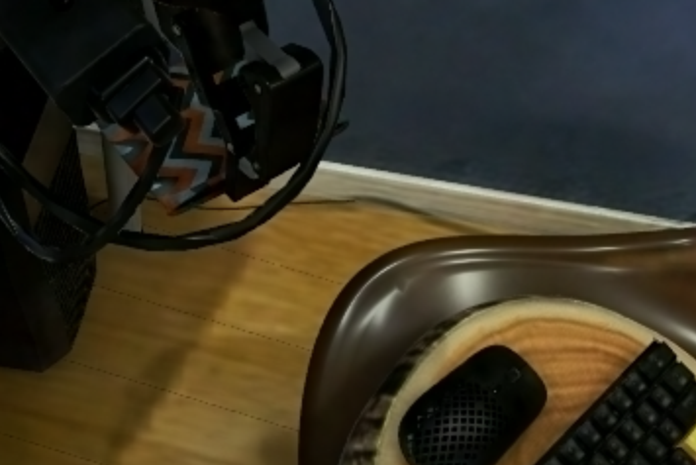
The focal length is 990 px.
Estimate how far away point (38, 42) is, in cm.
29.3
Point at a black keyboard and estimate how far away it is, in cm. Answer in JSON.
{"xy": [655, 464], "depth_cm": 68.0}
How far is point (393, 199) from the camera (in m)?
1.467
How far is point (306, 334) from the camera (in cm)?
134.2
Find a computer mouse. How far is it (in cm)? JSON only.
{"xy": [436, 432], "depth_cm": 66.6}
